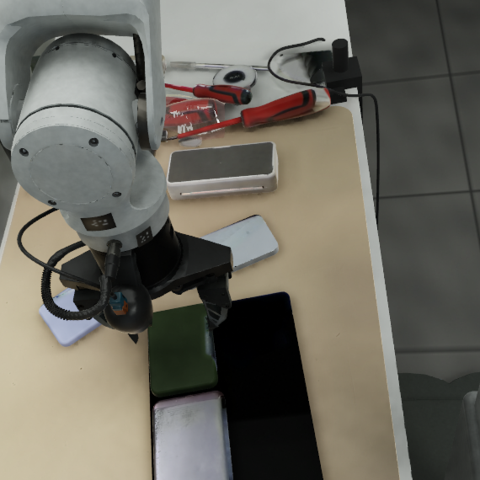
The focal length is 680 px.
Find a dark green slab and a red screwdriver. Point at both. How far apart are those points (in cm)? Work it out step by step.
Dark green slab: at (188, 368), depth ~ 66.0 cm
Red screwdriver: at (322, 97), depth ~ 83.1 cm
Difference in the image plane ~ 35.4 cm
Depth difference = 83.1 - 66.0 = 17.1 cm
Straight-line distance = sqrt(difference in the image plane**2 + depth difference**2) = sqrt(35.4**2 + 17.1**2) = 39.3 cm
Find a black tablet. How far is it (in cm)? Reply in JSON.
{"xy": [274, 446], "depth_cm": 60.9}
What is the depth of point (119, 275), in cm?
51.3
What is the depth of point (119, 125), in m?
0.41
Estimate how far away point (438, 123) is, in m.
1.83
